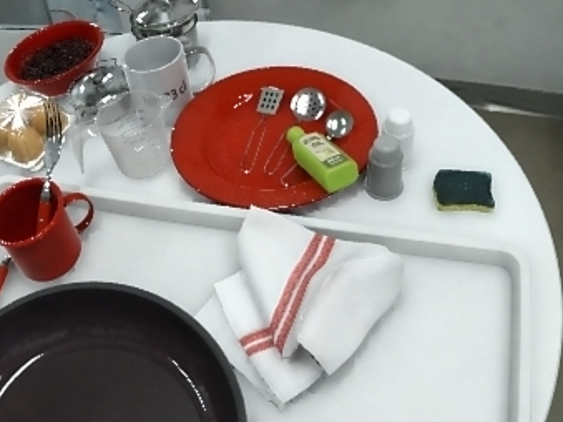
The range from the camera to the fork at pixel x=45, y=208 is 23.9 inches.
The range from the camera to the white towel at pixel x=253, y=316 is 22.1 inches.
The range from the camera to point x=489, y=271 is 23.2 inches.
